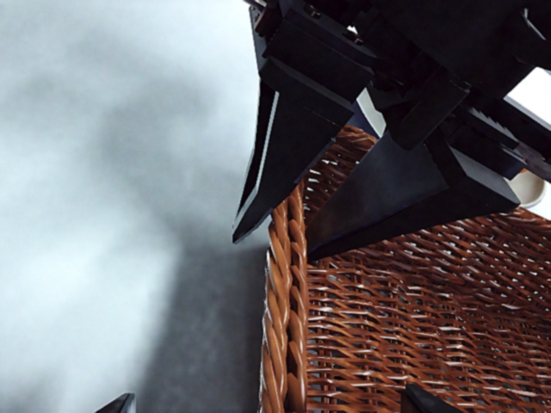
**Do you think the surface at (164, 208) or the surface at (422, 62) is closer to the camera?**
the surface at (422, 62)

**In three-dimensional space, how far apart are the surface at (364, 377) and the surface at (164, 208)? Use cm.**
roughly 11.8 centimetres

**Let me know whether the surface at (364, 377) is farther from the camera than 16 centimetres. (Y/N)**
Y

**Distance of the surface at (71, 387) from camera < 9 centimetres? (Y/N)**
N

**Quick one: the surface at (112, 305) or the surface at (174, 132), which is farther out from the camera?**
the surface at (174, 132)

**what is distance of the surface at (116, 412) to the camera
Use cm.**
roughly 11.2 centimetres

**If you measured straight from the surface at (116, 412) to the surface at (71, 387) with a ruler, what would you get? Use cm.**
roughly 7.6 centimetres

